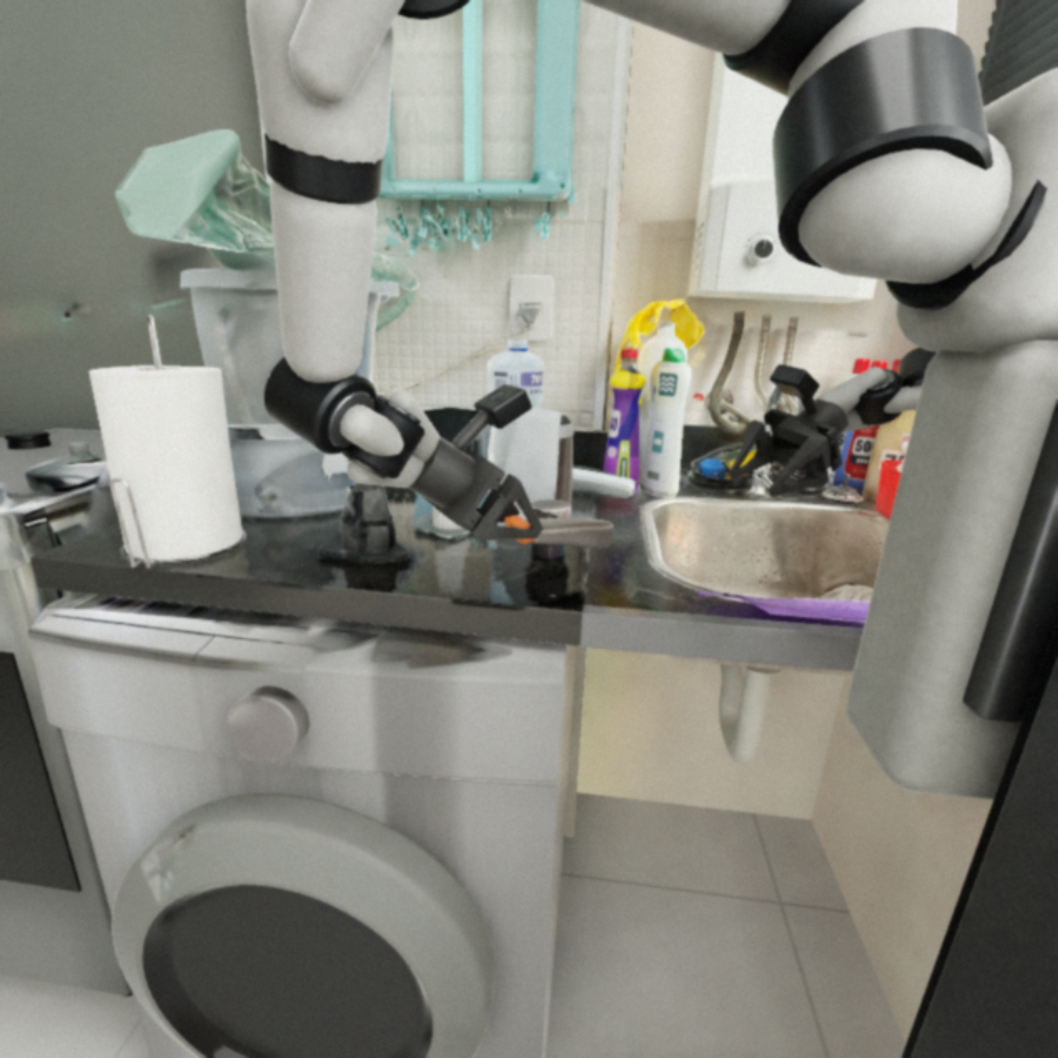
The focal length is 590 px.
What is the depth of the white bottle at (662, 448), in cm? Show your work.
Real span ≈ 23.7 cm
Edge pixels: (658, 497), (672, 362)
Span in the image = √((672 − 658)² + (497 − 362)²) = 136 px
Depth = focal length × real span ÷ span in the image = 590 × 23.7 ÷ 136 = 102.8 cm
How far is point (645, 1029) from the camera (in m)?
1.08
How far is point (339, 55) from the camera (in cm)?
27.1
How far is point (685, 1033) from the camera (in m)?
1.07
